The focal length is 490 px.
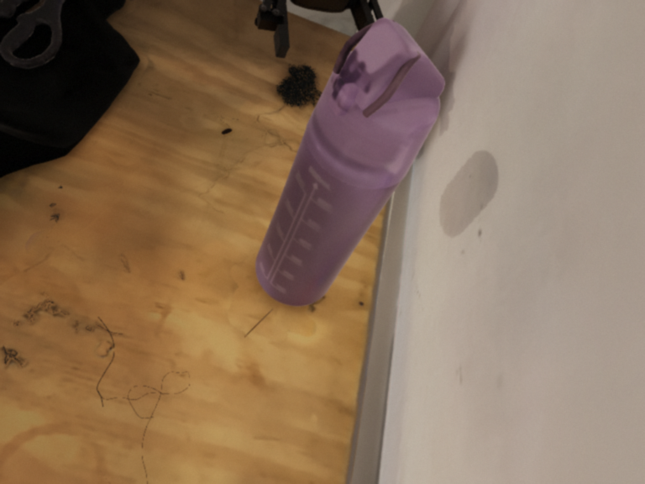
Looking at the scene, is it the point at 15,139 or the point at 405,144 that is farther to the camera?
the point at 15,139

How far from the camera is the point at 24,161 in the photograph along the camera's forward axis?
0.419m

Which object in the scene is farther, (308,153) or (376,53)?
(308,153)

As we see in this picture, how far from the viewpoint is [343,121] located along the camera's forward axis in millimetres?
266

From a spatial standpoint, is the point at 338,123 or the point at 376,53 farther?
the point at 338,123

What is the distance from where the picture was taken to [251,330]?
0.408 m

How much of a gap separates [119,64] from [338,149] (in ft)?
1.136

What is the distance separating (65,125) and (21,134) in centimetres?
4.8

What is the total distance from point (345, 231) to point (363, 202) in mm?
34

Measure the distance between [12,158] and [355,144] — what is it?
30.7cm

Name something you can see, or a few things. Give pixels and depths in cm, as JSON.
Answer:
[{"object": "black handled scissors", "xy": [31, 18], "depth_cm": 47.4}, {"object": "purple water bottle", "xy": [330, 205], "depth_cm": 31.1}]

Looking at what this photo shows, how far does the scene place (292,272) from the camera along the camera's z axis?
383 millimetres

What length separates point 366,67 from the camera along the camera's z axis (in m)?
0.245

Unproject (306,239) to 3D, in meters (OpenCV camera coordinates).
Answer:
(-0.011, -0.002, 0.346)

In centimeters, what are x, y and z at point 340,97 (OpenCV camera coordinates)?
(0.9, -7.4, 25.3)

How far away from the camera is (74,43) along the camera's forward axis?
0.497m

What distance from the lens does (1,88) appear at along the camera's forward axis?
435mm

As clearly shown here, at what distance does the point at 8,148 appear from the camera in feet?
1.304
